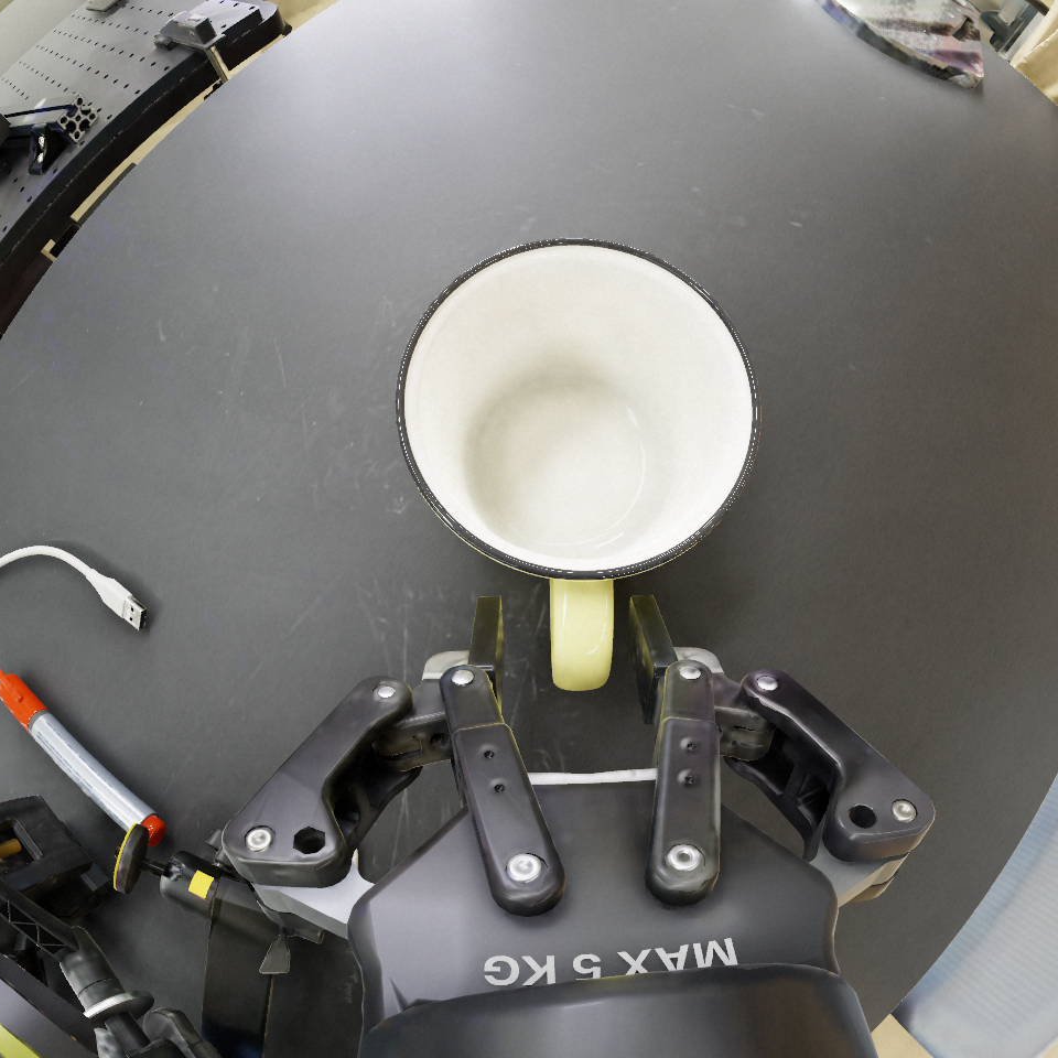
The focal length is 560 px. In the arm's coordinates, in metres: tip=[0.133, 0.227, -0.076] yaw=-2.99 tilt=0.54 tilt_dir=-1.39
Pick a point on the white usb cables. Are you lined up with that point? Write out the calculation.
White usb cables: pixel (117, 593)
Going straight down, the gripper lands at: (563, 617)
Offset right in the picture: about -0.201 m
Offset up in the picture: about 0.003 m
Picture right, in the arm's axes = (cos(yaw), sin(yaw)) = (cos(-2.99), sin(-2.99)) = (-0.989, -0.151)
Picture up, in the arm's axes = (-sin(yaw), cos(yaw)) = (0.151, -0.989)
Move = offset right * picture right + offset up * picture up = -0.201 * (-0.989, -0.151) + 0.003 * (0.151, -0.989) = (0.199, 0.027) m
New position = tip + move = (0.133, 0.227) + (0.199, 0.027) = (0.332, 0.254) m
Distance to move = sqrt(0.199^2 + 0.027^2) = 0.201 m
Lined up (within 0.02 m)? 0.201 >= 0.02, so no
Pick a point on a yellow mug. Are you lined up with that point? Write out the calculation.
Yellow mug: pixel (603, 444)
Going straight down, the gripper lands at: (563, 617)
Offset right in the picture: about 0.017 m
Offset up in the picture: about 0.067 m
Picture right, in the arm's axes = (cos(yaw), sin(yaw)) = (cos(-2.99), sin(-2.99)) = (-0.989, -0.151)
Picture up, in the arm's axes = (-sin(yaw), cos(yaw)) = (0.151, -0.989)
Move = offset right * picture right + offset up * picture up = 0.017 * (-0.989, -0.151) + 0.067 * (0.151, -0.989) = (-0.007, -0.069) m
New position = tip + move = (0.133, 0.227) + (-0.007, -0.069) = (0.126, 0.158) m
Distance to move = sqrt((-0.007)^2 + (-0.069)^2) = 0.069 m
Lined up (within 0.02 m)? 0.069 >= 0.02, so no
